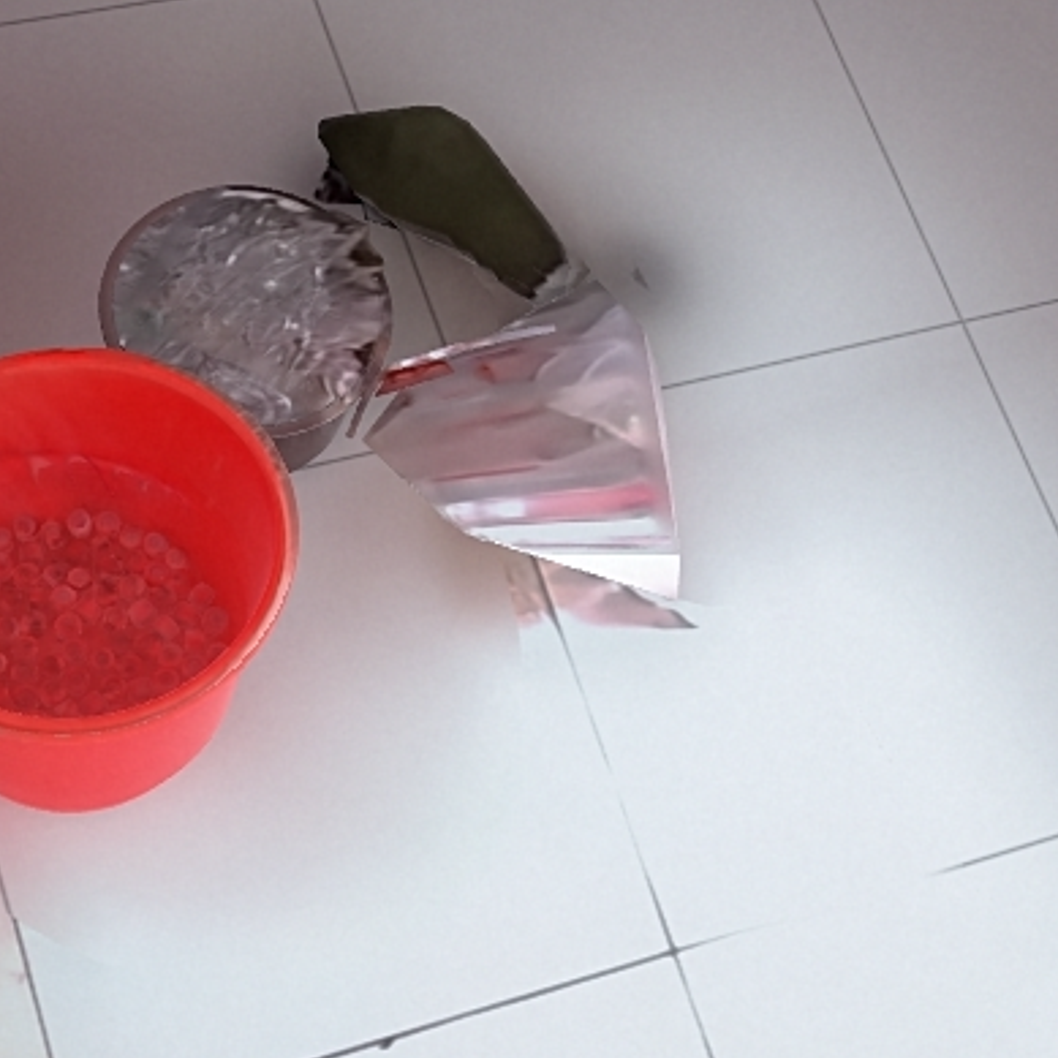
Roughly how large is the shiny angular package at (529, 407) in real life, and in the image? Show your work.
Real size ≈ 30.5 cm
Edges: (391, 364), (668, 450)
Size in the image = √((668 - 391)² + (450 - 364)²) = 290 px
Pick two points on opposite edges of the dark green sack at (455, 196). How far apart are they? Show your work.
Real size ≈ 12.6 cm
Edges: (416, 236), (497, 155)
Size in the image = √((497 - 416)² + (236 - 155)²) = 115 px
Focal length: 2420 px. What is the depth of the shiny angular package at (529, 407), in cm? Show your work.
Depth = focal length · real size / size in the image = 2420 · 30.5 / 290 = 254.5 cm
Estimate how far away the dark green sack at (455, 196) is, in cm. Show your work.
Depth = focal length · real size / size in the image = 2420 · 12.6 / 115 = 265.1 cm
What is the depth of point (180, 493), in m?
2.328
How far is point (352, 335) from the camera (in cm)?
242.4
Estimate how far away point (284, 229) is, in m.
2.443
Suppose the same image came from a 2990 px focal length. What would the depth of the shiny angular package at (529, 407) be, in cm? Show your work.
Depth = focal length · real size / size in the image = 2990 · 30.5 / 290 = 314.5 cm
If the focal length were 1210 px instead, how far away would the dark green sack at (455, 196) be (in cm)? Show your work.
Depth = focal length · real size / size in the image = 1210 · 12.6 / 115 = 132.6 cm
